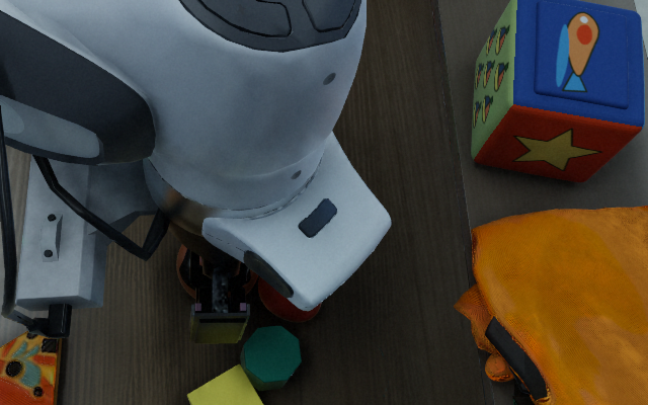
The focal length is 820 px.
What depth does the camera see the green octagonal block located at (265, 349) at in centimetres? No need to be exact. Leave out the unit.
55
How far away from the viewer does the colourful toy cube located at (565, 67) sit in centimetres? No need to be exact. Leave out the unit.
45
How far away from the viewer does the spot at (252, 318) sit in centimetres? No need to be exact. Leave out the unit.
59
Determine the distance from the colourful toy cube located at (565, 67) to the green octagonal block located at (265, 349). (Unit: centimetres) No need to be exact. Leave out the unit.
26
